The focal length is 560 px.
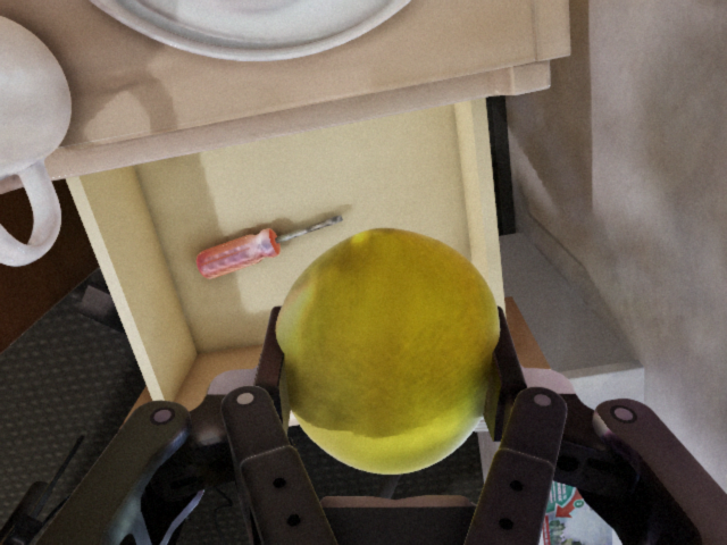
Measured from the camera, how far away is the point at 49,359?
1.245 metres

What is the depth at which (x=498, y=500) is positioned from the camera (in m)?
0.106

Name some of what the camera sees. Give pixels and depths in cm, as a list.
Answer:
- red screwdriver [270, 245]: 52.9 cm
- yellow lemon [353, 368]: 13.9 cm

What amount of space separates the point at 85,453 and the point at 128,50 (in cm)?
128.8

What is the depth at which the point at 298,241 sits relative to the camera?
1.827ft

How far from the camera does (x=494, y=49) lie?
31.3cm

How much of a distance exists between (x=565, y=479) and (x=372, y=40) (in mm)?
256

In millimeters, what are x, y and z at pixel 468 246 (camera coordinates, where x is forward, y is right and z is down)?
(557, 105, -25)

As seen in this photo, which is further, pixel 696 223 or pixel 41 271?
pixel 41 271

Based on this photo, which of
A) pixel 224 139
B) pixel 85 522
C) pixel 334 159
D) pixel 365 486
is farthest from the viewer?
pixel 365 486

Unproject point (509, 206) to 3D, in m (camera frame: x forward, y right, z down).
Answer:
(1.011, 0.264, -0.120)

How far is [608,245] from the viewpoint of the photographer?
0.579 metres

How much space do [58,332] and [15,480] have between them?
1.506 feet

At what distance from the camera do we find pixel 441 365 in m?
0.140

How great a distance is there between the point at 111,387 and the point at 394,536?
1319 millimetres

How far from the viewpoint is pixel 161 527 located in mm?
130

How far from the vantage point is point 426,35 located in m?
0.311

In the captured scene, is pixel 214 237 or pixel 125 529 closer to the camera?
pixel 125 529
